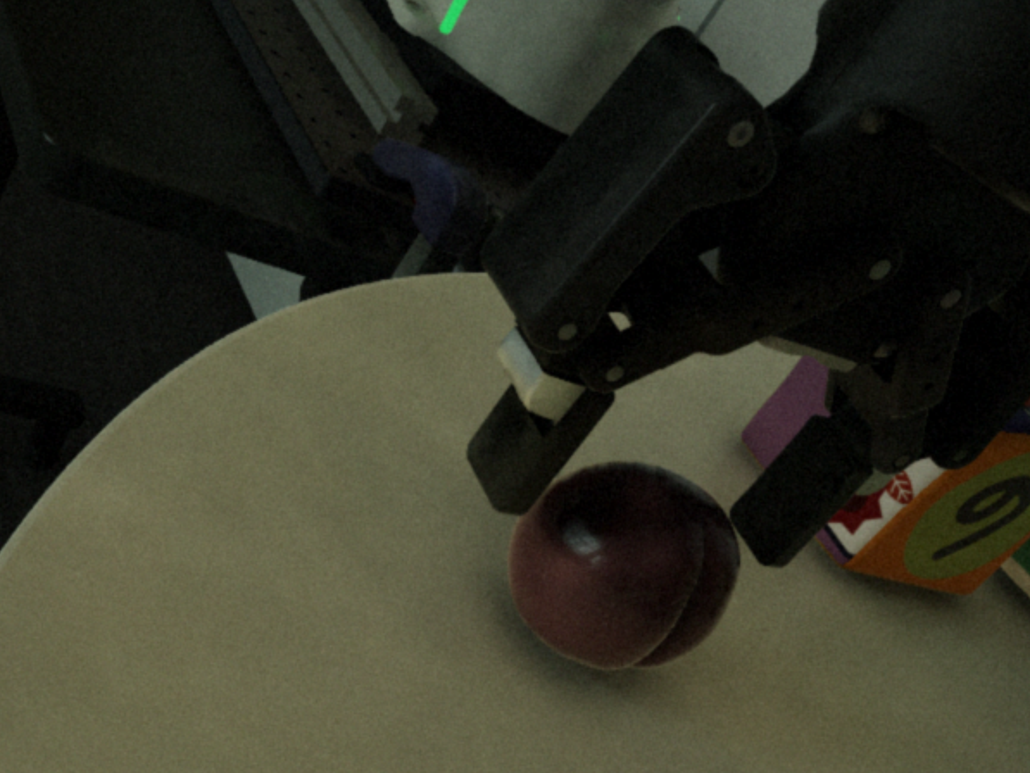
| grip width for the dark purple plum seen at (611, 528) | 5.5 cm |
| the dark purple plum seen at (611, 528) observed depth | 30.1 cm |
